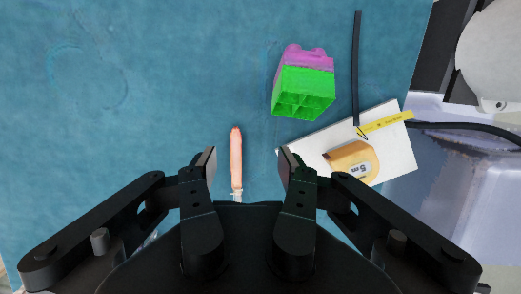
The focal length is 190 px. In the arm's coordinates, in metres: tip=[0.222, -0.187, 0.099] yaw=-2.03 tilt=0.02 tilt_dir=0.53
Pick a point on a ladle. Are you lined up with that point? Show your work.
Ladle: at (238, 169)
Spot straight below the gripper: (249, 118)
Gap right in the picture ≈ -0.016 m
Gap up in the picture ≈ -0.076 m
Picture right, in the arm's axes = (cos(yaw), sin(yaw)) = (cos(-2.03), sin(-2.03)) = (-0.443, -0.896)
Picture up, in the arm's axes = (-sin(yaw), cos(yaw)) = (0.896, -0.443)
Move = gap right × picture right + gap up × picture up = -0.016 × (-0.443, -0.896) + (-0.076) × (0.896, -0.443) = (-0.061, 0.048) m
Goal = tip + move = (0.222, -0.187) + (-0.061, 0.048) = (0.161, -0.139) m
Length of the move = √((-0.061)² + 0.048²) = 0.078 m
Lined up (within 0.02 m)? 0.078 ≥ 0.02, so no
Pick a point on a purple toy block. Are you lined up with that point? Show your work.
Purple toy block: at (322, 64)
Spot straight below the gripper: (249, 118)
Gap right in the picture ≈ 0.088 m
Gap up in the picture ≈ 0.078 m
Picture right, in the arm's axes = (cos(yaw), sin(yaw)) = (cos(-2.03), sin(-2.03)) = (-0.443, -0.896)
Picture up, in the arm's axes = (-sin(yaw), cos(yaw)) = (0.896, -0.443)
Move = gap right × picture right + gap up × picture up = 0.088 × (-0.443, -0.896) + 0.078 × (0.896, -0.443) = (0.031, -0.113) m
Goal = tip + move = (0.222, -0.187) + (0.031, -0.113) = (0.253, -0.300) m
Length of the move = √(0.031² + (-0.113)²) = 0.117 m
Lined up (within 0.02 m)? 0.117 ≥ 0.02, so no
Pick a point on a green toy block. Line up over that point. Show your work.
Green toy block: at (288, 101)
Spot straight below the gripper: (249, 118)
Gap right in the picture ≈ 0.049 m
Gap up in the picture ≈ 0.033 m
Picture right, in the arm's axes = (cos(yaw), sin(yaw)) = (cos(-2.03), sin(-2.03)) = (-0.443, -0.896)
Picture up, in the arm's axes = (-sin(yaw), cos(yaw)) = (0.896, -0.443)
Move = gap right × picture right + gap up × picture up = 0.049 × (-0.443, -0.896) + 0.033 × (0.896, -0.443) = (0.008, -0.059) m
Goal = tip + move = (0.222, -0.187) + (0.008, -0.059) = (0.230, -0.246) m
Length of the move = √(0.008² + (-0.059)²) = 0.060 m
Lined up before moving (within 0.02 m)? 0.060 ≥ 0.02, so no
